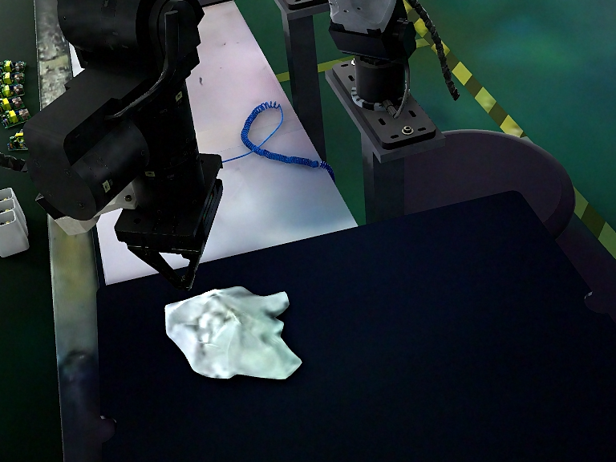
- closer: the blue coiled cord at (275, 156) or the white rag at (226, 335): The white rag.
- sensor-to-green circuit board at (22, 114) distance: 114.2 cm.
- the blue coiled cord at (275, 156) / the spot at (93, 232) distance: 25.2 cm.
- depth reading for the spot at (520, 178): 134.3 cm.
